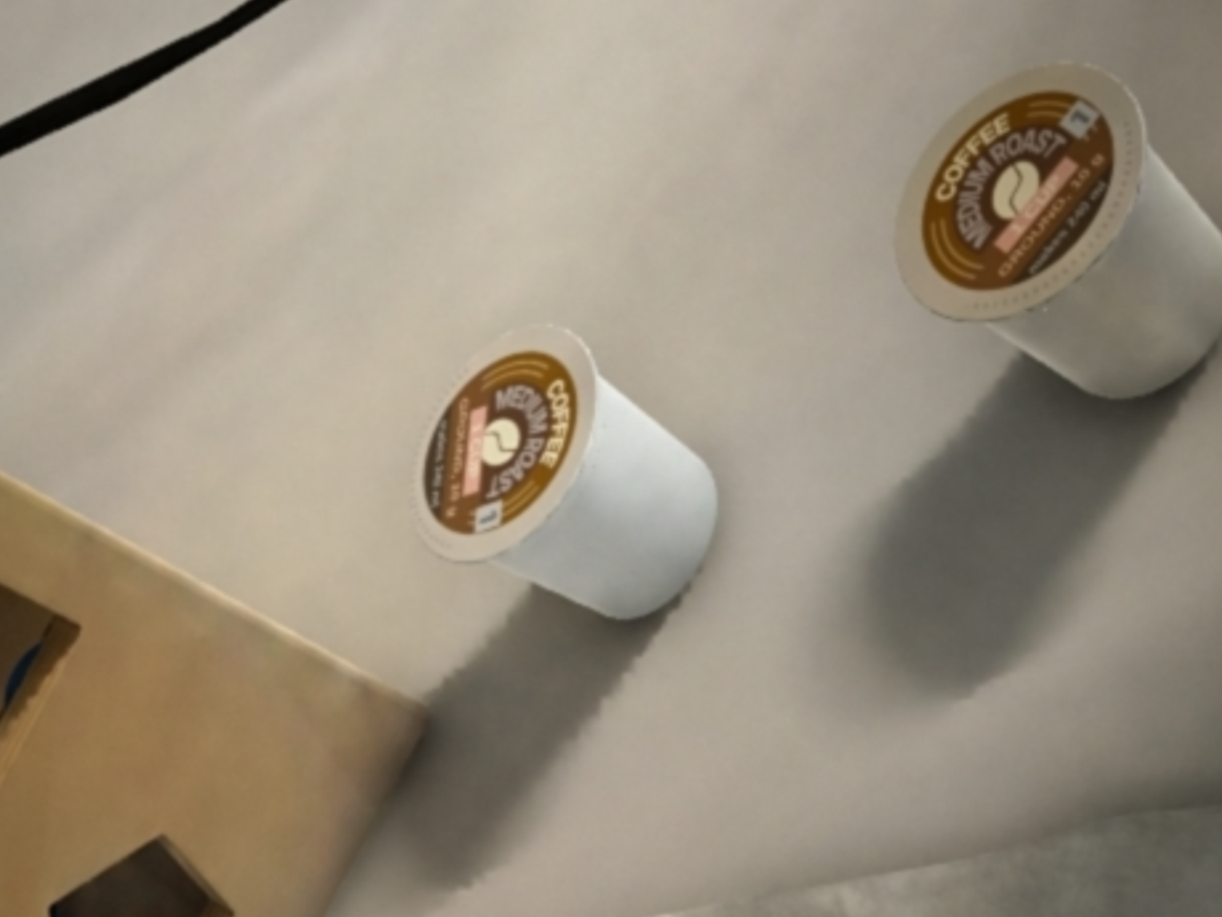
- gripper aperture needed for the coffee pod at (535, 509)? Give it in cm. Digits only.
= 6
